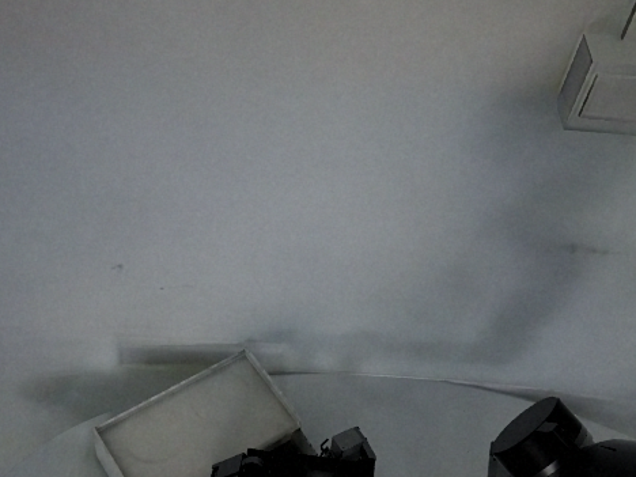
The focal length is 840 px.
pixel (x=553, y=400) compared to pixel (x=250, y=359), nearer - pixel (x=553, y=400)
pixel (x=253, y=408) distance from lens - 1137 millimetres
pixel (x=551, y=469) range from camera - 675 millimetres
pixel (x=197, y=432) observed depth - 1104 millimetres
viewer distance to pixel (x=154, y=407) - 1123 millimetres
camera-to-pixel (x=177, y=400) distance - 1133 millimetres
